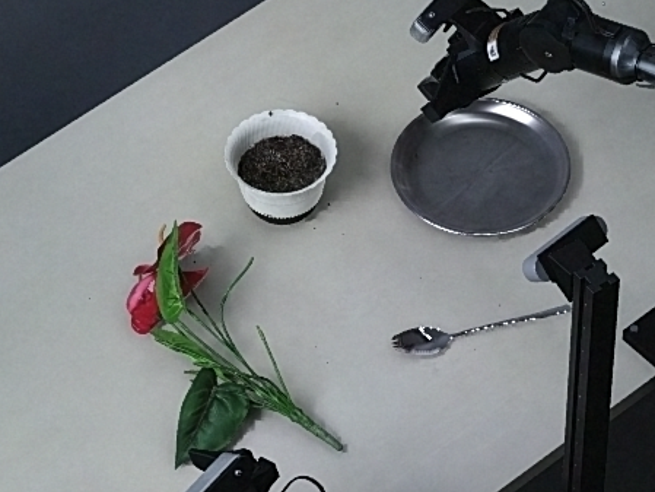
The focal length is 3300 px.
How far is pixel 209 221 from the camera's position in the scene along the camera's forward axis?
144.74 inches

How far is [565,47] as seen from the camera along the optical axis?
3.263 m

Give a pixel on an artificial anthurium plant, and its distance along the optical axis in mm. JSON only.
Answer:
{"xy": [221, 410], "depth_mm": 3478}

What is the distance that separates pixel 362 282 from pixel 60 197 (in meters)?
0.361

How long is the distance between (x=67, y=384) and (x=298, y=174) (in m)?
0.350

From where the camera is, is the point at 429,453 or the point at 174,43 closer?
the point at 429,453

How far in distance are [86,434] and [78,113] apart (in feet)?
3.105

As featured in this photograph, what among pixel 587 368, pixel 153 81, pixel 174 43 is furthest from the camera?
pixel 174 43

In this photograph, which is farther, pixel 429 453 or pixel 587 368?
pixel 429 453

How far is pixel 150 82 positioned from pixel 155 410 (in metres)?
0.466

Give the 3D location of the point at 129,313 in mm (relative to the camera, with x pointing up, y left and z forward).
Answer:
(-73, 217, 3599)

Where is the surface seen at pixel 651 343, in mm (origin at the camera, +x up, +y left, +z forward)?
(-105, -347, 3535)

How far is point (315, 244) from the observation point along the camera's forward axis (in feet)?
11.983

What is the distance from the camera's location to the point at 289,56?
3.826m

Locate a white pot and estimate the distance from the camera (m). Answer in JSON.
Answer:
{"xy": [264, 203], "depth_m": 3.621}

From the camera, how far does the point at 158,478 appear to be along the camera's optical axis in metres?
3.463

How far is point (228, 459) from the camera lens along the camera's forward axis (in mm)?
3125

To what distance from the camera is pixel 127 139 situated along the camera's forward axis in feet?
12.313

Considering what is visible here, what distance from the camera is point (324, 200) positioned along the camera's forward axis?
369.1 cm

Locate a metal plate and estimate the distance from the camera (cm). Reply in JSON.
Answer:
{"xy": [473, 184], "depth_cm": 369.8}
